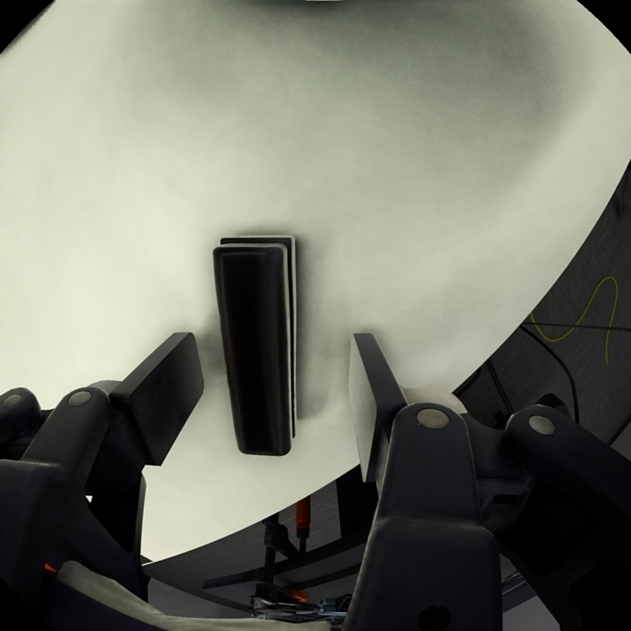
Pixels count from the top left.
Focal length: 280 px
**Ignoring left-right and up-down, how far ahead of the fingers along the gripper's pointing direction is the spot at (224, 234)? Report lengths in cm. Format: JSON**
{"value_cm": 0.5}

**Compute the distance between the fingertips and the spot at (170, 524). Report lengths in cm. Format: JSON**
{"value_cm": 15.6}

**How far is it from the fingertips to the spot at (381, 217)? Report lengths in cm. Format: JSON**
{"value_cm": 5.5}

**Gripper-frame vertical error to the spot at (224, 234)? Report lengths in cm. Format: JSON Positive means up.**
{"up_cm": 3.9}

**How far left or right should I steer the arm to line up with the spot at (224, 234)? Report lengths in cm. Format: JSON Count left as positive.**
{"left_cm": 1.4}

